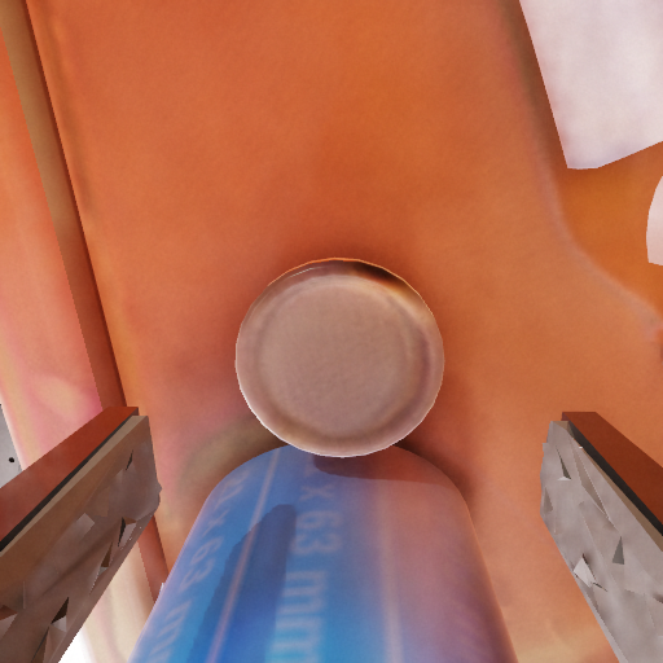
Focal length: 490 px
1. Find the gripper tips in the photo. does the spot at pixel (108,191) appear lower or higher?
Higher
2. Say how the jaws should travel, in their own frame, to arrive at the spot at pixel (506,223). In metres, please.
0.035 right / 0.030 up / 0.054 forward
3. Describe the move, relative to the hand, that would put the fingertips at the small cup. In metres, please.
0.001 right / 0.008 up / 0.029 forward
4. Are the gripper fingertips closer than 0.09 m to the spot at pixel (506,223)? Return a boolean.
True
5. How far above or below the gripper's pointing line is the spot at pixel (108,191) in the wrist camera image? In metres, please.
0.037 up
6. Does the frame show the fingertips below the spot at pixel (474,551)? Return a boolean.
False
